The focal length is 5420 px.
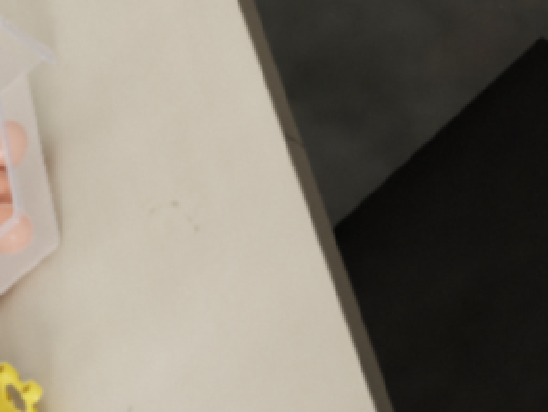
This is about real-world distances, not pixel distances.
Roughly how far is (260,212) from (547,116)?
111.0 centimetres

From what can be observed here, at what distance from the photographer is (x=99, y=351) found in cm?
448.0

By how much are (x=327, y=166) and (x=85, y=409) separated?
46.42 inches

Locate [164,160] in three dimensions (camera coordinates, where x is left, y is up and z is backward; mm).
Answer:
(92, 38, -4545)

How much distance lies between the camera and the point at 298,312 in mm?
4305

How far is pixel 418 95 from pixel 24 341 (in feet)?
3.551

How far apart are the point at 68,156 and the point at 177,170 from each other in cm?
16.2

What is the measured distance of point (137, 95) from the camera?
4622mm

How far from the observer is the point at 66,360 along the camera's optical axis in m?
4.508

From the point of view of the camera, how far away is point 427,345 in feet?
17.842

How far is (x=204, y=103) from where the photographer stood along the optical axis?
4.543 meters

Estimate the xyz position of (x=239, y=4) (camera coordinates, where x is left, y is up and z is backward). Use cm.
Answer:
(2.9, 17.0, -457.7)

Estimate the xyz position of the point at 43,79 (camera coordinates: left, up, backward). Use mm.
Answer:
(202, 110, -4741)

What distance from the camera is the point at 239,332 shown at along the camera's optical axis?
4351 millimetres

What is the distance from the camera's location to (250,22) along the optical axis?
456.8 centimetres

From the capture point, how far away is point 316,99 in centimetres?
553.7
